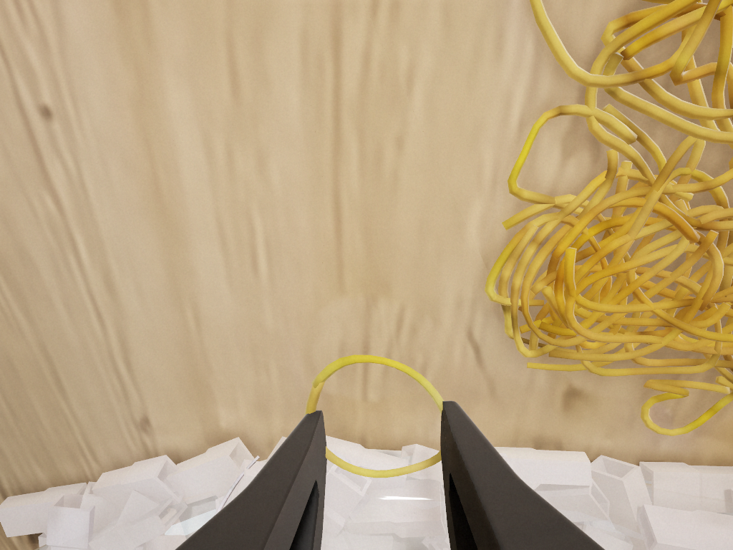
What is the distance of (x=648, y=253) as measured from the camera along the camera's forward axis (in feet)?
0.373

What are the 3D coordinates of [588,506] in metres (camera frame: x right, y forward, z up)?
(0.061, 0.136, -0.063)

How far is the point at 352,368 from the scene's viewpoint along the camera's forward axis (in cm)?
14.1

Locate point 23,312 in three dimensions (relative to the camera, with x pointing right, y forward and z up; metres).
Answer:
(-0.094, 0.137, -0.010)

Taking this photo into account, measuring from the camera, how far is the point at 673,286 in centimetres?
12.4

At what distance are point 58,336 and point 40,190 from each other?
44 mm

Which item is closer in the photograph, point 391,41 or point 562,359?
point 391,41

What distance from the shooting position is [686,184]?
0.106m

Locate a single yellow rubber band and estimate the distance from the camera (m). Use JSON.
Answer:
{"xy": [330, 372], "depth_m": 0.103}

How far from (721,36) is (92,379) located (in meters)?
0.174

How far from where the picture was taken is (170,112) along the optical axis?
109mm

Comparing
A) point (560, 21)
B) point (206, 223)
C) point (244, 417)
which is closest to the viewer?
point (560, 21)

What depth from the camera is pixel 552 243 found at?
11.5cm

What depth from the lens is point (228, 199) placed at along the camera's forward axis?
118 mm

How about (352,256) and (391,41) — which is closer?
(391,41)

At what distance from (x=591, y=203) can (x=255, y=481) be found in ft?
0.293

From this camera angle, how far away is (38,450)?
163mm

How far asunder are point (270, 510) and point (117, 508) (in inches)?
4.65
